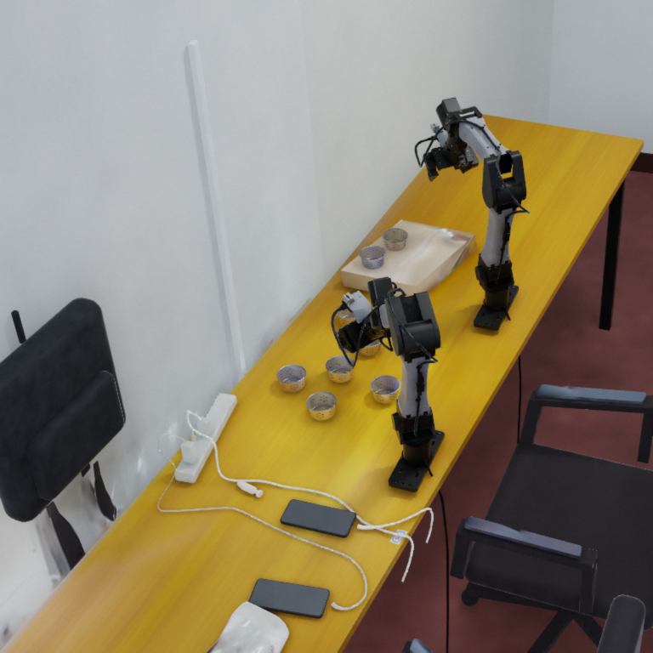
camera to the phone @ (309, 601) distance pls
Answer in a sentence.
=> It's about 2.38 m away.
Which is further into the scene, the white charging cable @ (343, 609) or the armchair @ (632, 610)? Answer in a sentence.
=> It's the white charging cable.
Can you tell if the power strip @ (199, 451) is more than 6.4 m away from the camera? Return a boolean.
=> False
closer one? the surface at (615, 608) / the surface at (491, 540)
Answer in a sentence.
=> The surface at (615, 608) is nearer the lens.
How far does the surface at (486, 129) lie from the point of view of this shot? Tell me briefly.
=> Approximately 2.93 m.
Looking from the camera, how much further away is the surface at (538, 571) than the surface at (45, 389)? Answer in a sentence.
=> That's about 0.61 m.
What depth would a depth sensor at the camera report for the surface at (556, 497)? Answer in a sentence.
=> It's roughly 2.99 m from the lens.
